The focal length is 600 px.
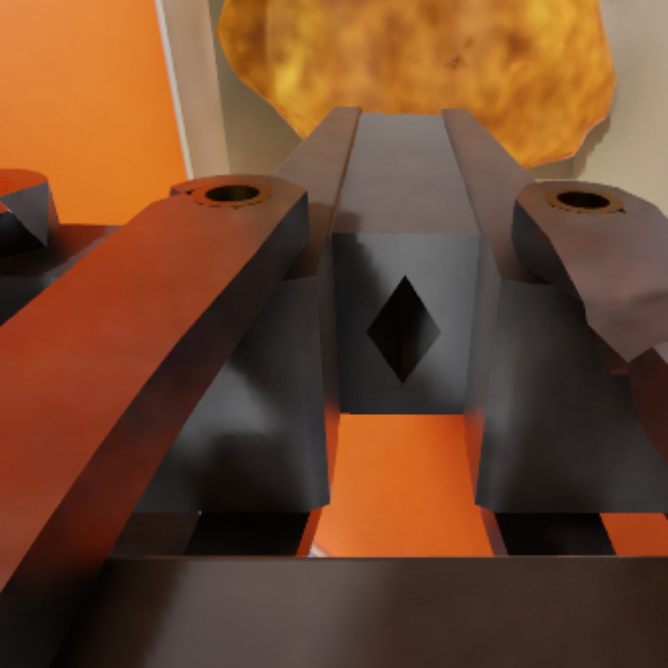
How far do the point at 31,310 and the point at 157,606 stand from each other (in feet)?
0.054

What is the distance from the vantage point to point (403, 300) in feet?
0.257

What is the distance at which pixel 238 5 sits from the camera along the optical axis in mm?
122

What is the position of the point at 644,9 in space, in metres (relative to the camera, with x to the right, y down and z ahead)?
(0.076, -0.079, 0.136)

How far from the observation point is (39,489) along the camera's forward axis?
0.068 ft

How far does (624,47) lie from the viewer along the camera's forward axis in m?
0.144

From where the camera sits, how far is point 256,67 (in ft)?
0.405

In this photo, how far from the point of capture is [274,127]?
15.5 cm

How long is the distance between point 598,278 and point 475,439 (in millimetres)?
25

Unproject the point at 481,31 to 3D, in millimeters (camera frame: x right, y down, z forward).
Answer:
(32, -62, 120)

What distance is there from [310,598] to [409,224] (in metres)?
0.041

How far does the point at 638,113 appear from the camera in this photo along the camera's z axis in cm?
14.3

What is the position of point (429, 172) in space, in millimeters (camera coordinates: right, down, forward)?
(12, -20, 71)

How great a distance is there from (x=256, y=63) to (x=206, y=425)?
0.094 meters

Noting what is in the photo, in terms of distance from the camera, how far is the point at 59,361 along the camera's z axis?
2.7 centimetres

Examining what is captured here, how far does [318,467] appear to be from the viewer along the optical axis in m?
0.054
